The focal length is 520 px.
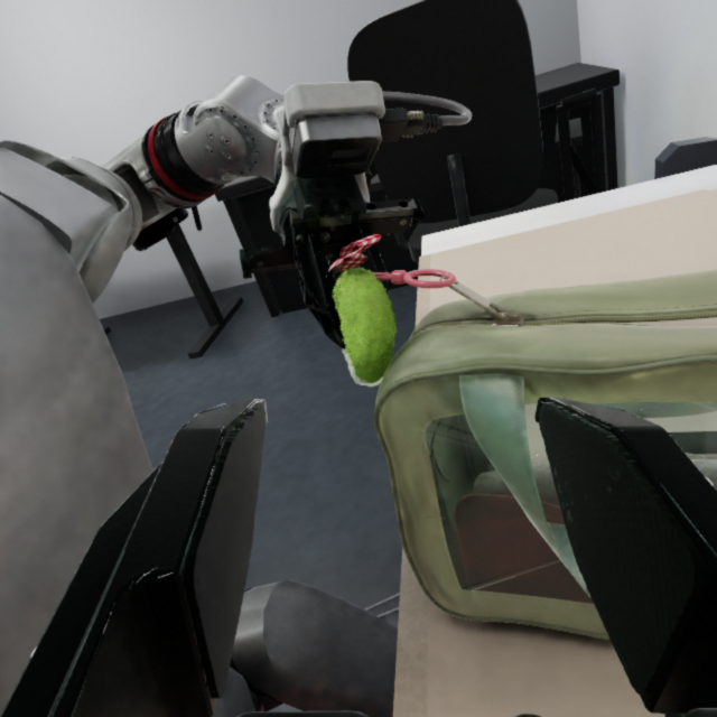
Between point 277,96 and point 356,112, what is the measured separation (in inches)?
5.37

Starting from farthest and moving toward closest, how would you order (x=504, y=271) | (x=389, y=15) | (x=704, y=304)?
(x=389, y=15)
(x=504, y=271)
(x=704, y=304)

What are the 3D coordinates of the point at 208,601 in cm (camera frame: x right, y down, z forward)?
(-1.8, 3.0, 6.3)

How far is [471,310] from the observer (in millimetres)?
242

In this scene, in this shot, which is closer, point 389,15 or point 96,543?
point 96,543

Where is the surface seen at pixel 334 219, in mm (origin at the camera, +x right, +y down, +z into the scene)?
(-14, -79, 295)

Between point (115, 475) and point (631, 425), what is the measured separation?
0.731 ft

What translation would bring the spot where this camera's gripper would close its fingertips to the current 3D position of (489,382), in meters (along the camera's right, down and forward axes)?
(0.041, 0.000, 0.091)

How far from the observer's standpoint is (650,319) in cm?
20.8

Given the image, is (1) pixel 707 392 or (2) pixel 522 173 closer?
(1) pixel 707 392

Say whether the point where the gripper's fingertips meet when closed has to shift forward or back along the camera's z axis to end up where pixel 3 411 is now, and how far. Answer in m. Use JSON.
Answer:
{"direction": "forward", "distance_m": 0.071}

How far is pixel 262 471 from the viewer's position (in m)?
1.715

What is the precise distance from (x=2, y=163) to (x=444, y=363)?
236 millimetres

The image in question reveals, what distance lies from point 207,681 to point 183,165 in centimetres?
38.5

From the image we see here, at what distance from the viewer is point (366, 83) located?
0.833ft

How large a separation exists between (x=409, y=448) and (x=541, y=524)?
0.198ft

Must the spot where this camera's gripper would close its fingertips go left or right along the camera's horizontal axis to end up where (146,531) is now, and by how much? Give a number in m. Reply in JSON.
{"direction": "left", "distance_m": 0.033}

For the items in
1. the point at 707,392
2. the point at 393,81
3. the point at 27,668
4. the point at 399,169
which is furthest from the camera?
the point at 399,169

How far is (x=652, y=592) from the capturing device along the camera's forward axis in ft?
0.217

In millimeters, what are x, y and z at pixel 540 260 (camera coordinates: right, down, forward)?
(226, -121, 643)

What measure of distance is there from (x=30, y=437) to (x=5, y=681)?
0.084 meters

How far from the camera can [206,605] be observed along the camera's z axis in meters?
0.062

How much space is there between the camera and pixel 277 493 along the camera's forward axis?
1.600 m

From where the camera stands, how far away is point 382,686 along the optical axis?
46.5 cm

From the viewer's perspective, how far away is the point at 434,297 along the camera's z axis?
0.641 meters

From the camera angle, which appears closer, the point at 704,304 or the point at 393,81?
the point at 704,304

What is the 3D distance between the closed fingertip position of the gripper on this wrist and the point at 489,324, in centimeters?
12.8
